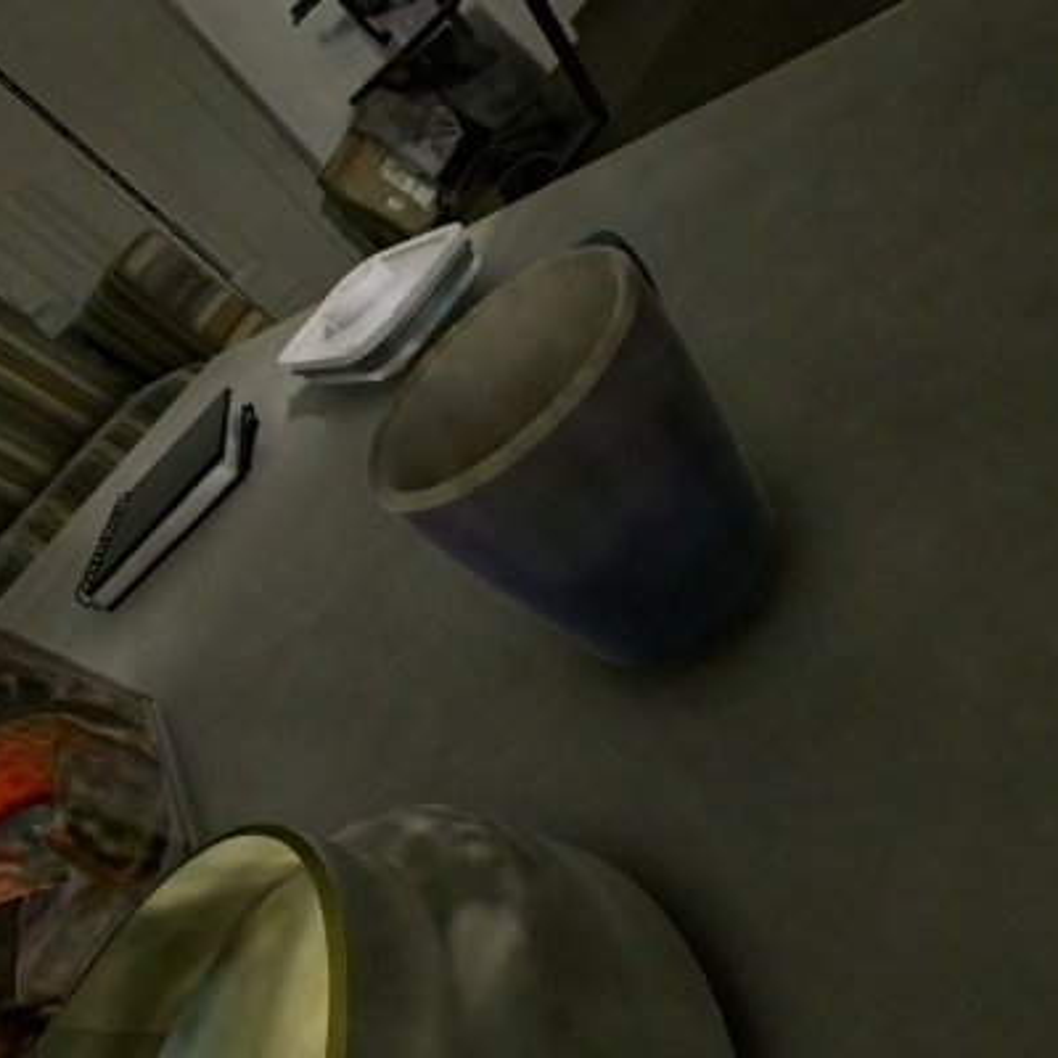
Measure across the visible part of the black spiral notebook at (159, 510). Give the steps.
Actual size: about 19.1 cm
Edges: (77, 595), (253, 414)
Size in the image = sqrt((253 - 77)^2 + (595 - 414)^2) = 252 px
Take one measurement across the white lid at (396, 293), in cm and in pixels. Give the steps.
Actual size: about 13.0 cm
Edges: (323, 383), (456, 222)
Size in the image = sqrt((456 - 323)^2 + (383 - 222)^2) = 209 px
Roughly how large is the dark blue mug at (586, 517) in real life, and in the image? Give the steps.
Actual size: about 8.4 cm
Edges: (469, 312), (670, 663)
Size in the image = sqrt((670 - 469)^2 + (663 - 312)^2) = 404 px
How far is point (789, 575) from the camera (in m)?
0.13
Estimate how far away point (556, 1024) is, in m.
0.06
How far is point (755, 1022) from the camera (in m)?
0.09
